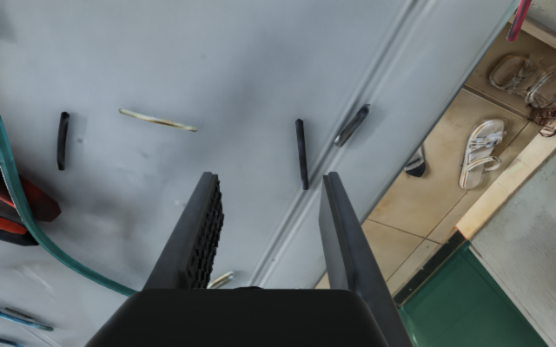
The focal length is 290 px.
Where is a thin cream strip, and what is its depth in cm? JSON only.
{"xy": [144, 118], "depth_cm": 15.8}
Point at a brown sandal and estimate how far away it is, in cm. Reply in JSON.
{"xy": [520, 77], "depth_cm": 79.0}
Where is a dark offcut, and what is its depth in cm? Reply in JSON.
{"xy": [357, 119], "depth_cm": 16.1}
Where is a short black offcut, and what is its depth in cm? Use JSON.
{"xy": [64, 119], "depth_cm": 15.7}
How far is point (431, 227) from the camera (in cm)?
112.6
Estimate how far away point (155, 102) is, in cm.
15.7
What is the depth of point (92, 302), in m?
0.24
